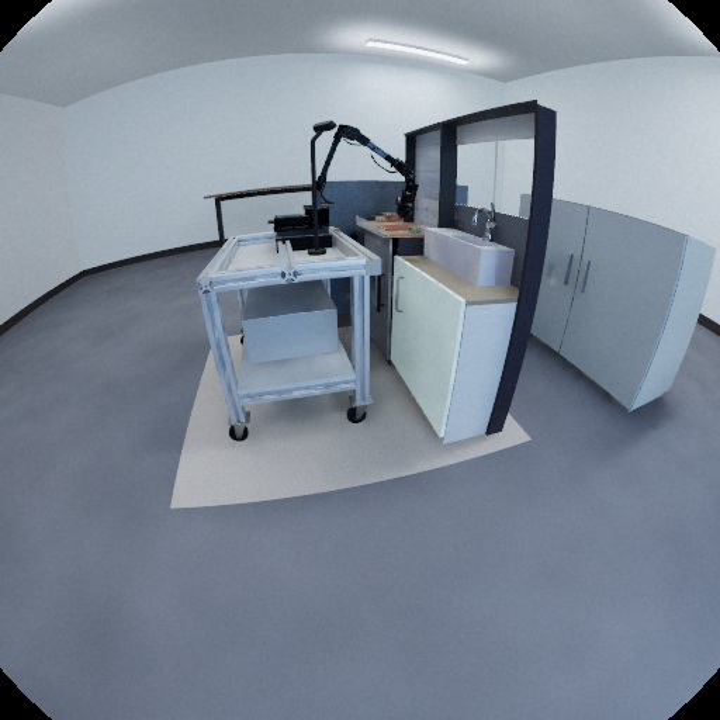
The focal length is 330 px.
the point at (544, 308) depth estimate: 132.8 cm
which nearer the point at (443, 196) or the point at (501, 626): The point at (501, 626)
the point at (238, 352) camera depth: 140.0 cm
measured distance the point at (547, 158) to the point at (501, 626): 97.9 cm
